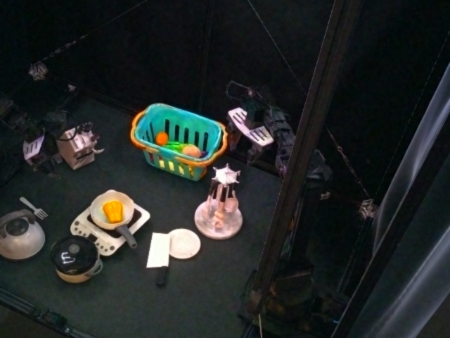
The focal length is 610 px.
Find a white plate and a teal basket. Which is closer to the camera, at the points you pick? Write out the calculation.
White plate: at (180, 243), depth ≈ 169.9 cm
Teal basket: at (162, 111), depth ≈ 188.9 cm
Comparison: 169.9 < 188.9
Closer: white plate
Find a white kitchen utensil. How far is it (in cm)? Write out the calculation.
Pixel: (157, 257)
Edge pixels: (148, 257), (168, 260)
Apparent size = √((168 − 148)² + (260 − 257)²) = 20 px
Real size ≈ 5.6 cm
Depth = focal length × real size / apparent size = 610 × 5.6 / 20 = 170.8 cm
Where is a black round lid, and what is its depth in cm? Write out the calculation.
Pixel: (79, 251)
Edge pixels: (50, 255), (97, 255)
Apparent size = 97 − 50 = 47 px
Real size ≈ 11.7 cm
Depth = focal length × real size / apparent size = 610 × 11.7 / 47 = 151.9 cm
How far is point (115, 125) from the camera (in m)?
1.979
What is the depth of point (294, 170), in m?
0.640
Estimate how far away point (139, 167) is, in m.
1.871
